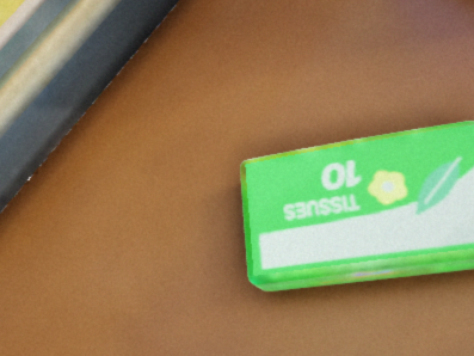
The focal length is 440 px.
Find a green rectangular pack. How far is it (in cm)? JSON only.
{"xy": [334, 234], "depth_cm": 13.9}
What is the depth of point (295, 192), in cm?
14.7
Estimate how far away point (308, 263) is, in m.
0.138
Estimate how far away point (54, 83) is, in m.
0.189
